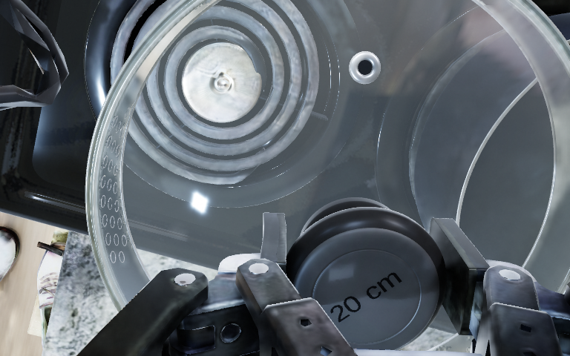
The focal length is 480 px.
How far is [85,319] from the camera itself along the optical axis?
1.538ft

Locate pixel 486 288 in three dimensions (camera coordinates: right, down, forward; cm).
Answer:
(5.0, 2.7, 11.9)

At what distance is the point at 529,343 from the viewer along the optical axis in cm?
9.1

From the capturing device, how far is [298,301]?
0.336 feet

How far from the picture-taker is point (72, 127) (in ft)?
1.142

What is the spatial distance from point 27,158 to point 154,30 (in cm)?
23.6

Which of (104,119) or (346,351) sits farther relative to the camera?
(104,119)

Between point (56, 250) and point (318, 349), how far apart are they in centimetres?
84.5

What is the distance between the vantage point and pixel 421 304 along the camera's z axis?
0.147m

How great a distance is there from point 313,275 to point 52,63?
88mm

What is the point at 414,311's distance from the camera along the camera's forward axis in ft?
0.483

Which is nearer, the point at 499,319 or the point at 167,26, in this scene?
the point at 499,319

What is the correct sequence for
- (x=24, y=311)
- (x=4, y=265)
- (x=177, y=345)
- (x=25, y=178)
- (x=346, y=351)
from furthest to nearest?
(x=24, y=311)
(x=4, y=265)
(x=25, y=178)
(x=177, y=345)
(x=346, y=351)

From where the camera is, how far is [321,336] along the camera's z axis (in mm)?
91

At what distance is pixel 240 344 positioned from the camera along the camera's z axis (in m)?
0.122

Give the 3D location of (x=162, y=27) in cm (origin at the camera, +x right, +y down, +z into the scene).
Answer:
(-4.3, -5.3, 16.9)

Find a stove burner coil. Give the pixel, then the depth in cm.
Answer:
(128, 27), 31.3 cm
